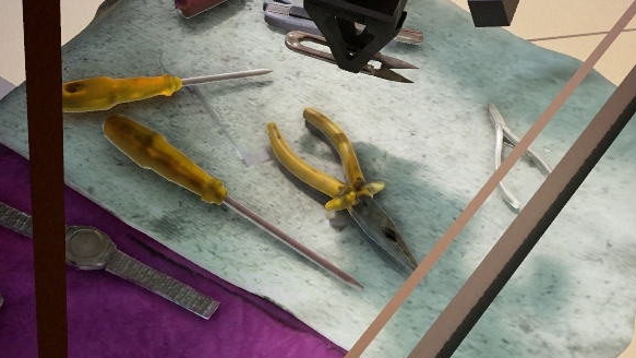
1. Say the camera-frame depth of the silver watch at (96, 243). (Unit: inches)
43.4
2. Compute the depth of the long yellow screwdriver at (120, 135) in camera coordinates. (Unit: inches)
45.0
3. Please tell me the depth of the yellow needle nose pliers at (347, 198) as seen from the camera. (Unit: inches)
44.8
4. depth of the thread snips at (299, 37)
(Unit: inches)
46.0
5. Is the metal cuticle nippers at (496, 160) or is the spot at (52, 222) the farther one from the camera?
metal cuticle nippers at (496, 160)
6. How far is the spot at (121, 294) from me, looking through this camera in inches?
42.9
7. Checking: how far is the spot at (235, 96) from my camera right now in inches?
47.6
